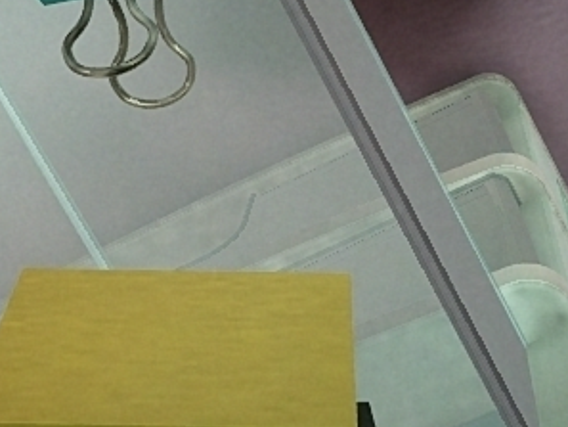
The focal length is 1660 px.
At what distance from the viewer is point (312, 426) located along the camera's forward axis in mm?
145

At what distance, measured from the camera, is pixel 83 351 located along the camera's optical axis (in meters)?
0.16

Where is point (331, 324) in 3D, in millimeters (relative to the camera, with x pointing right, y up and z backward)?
(5, -11, -164)

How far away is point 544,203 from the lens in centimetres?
35.0

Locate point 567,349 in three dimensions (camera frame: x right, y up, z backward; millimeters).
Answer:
(49, -23, -288)

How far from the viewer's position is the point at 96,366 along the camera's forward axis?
0.509ft

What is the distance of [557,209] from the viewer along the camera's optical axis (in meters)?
0.36

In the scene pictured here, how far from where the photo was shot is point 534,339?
0.972 feet

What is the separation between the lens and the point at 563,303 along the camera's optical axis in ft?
0.96

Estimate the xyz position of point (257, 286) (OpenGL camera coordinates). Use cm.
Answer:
(-0.3, -0.8, -17.3)

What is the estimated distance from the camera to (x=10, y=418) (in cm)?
14.5

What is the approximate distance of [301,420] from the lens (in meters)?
0.15
